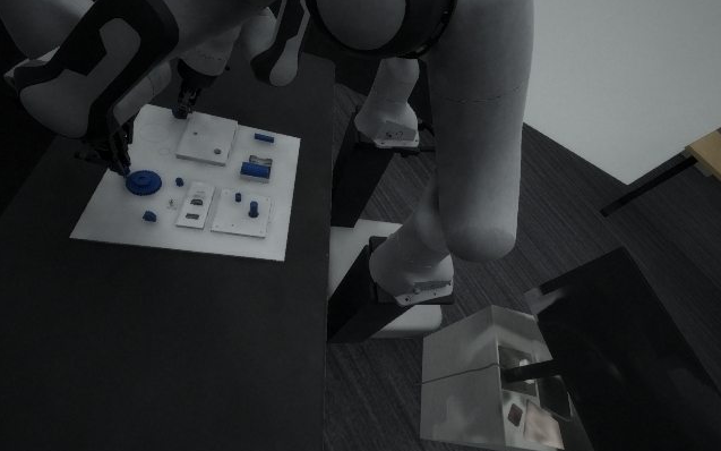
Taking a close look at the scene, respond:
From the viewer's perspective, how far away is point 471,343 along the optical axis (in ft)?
3.604

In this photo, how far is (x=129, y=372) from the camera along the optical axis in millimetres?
534

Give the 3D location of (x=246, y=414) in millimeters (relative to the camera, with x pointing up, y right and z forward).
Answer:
(-323, -193, 547)

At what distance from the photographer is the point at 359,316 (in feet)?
2.799

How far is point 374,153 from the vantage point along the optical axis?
102.4 cm

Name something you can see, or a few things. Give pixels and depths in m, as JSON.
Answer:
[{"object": "white board", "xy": [178, 210], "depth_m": 0.691}, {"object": "cabinet", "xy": [443, 407], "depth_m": 1.157}, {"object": "pale pinkish sheet", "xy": [541, 434], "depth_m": 0.858}, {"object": "monitor", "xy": [676, 403], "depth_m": 0.589}, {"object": "large blue gear", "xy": [154, 185], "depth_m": 0.693}]

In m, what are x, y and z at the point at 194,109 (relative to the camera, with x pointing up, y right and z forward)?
(0.307, -0.437, 0.852)

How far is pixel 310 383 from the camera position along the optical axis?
0.597 meters

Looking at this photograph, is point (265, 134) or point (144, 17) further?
point (265, 134)

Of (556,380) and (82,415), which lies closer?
(82,415)

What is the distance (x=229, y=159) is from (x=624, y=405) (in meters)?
1.078

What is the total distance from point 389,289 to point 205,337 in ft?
1.234

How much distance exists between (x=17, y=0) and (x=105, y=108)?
15.6 centimetres

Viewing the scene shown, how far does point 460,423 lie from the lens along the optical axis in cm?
103.6

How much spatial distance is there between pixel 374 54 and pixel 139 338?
1.962 ft

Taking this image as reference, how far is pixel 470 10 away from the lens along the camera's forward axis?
26.0 centimetres

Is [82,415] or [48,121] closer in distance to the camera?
[48,121]

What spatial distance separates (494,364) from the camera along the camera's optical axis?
0.935 m
